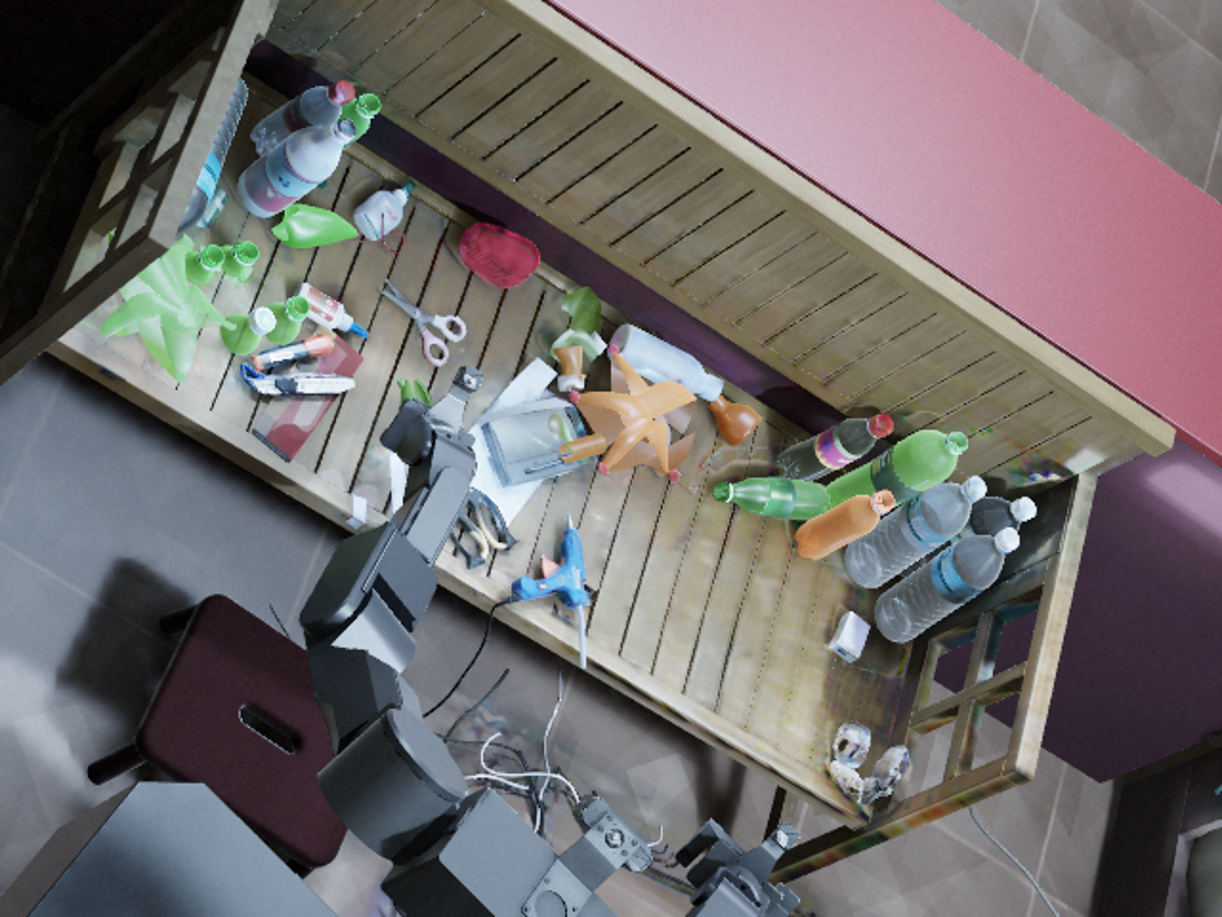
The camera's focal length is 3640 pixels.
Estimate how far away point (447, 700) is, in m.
4.847
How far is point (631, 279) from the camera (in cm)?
474.2
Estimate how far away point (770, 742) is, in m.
4.677
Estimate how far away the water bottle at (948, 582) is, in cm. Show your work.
Real size ≈ 7.2 cm
Edge pixels: (932, 558), (962, 603)
Size in pixels = √((962 − 932)² + (603 − 558)²) = 54 px
Distance = focal length × real size / size in pixels = 3640 × 7.2 / 54 = 485.3 cm
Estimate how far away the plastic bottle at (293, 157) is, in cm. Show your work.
Real size ≈ 6.8 cm
Edge pixels: (281, 141), (315, 186)
Size in pixels = √((315 − 281)² + (186 − 141)²) = 56 px
Distance = focal length × real size / size in pixels = 3640 × 6.8 / 56 = 442.0 cm
